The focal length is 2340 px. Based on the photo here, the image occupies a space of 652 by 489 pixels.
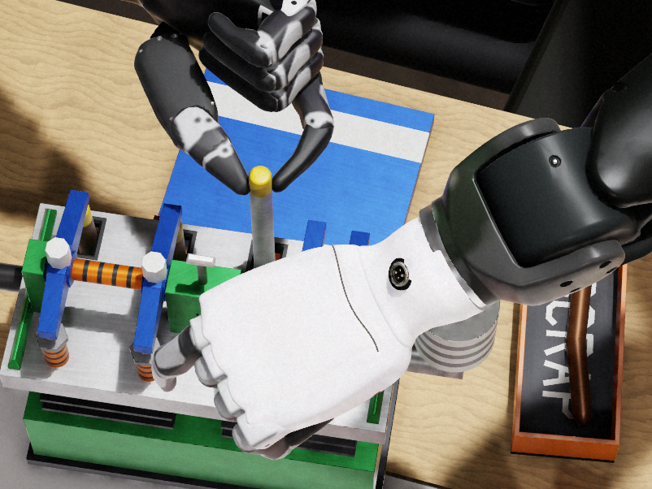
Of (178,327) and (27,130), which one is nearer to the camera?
(178,327)

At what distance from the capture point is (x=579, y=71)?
1.74 m

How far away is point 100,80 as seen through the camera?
1.52 metres

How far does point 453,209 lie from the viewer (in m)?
1.09

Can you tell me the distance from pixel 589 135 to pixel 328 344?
0.16 metres

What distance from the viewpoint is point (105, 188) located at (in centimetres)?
148.1

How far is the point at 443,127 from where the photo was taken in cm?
150.1

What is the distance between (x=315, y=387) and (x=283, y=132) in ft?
1.29

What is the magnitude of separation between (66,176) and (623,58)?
47.2 cm

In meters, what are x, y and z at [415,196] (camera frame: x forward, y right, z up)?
(1.479, 0.056, 0.030)

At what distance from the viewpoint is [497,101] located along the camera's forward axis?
2.38 meters

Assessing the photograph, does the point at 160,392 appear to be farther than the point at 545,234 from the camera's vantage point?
Yes

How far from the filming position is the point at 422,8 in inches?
74.79

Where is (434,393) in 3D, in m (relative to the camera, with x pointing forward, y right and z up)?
(1.421, 0.066, -0.090)

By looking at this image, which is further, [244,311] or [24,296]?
[24,296]

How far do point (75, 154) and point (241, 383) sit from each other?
0.40 metres

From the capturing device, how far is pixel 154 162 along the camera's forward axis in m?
1.49
